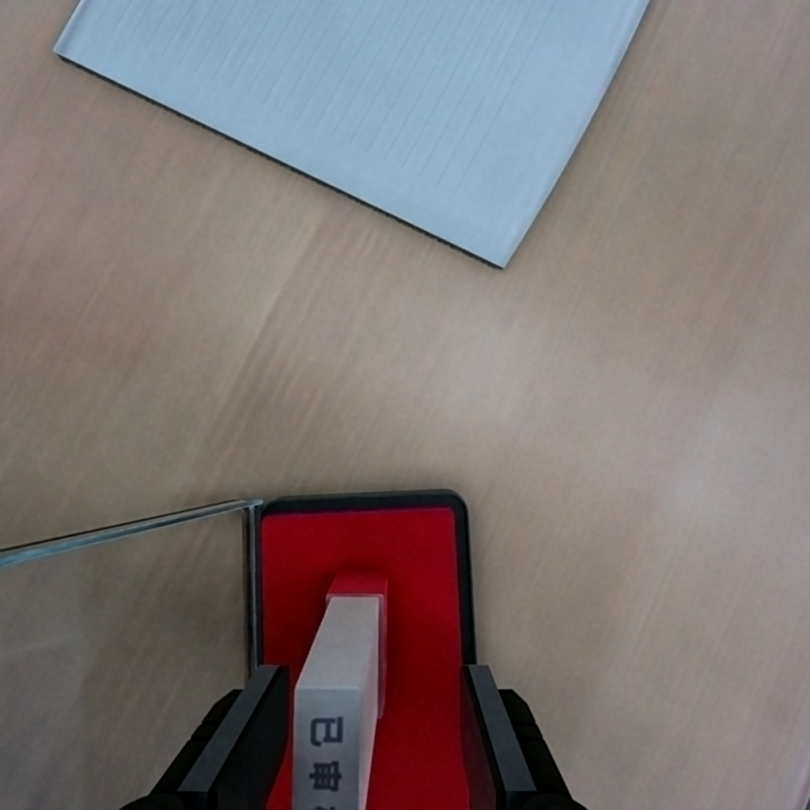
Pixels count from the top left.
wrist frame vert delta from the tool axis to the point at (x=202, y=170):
up: 17.8cm
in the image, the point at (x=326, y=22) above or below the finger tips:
above
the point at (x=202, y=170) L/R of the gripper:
left
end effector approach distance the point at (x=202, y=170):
5.7cm
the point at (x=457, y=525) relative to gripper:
right: 2.8cm / up: 3.3cm / forward: 5.2cm
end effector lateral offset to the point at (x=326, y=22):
left: 2.5cm
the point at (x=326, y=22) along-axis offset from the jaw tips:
5.3cm
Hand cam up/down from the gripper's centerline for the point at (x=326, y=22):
up
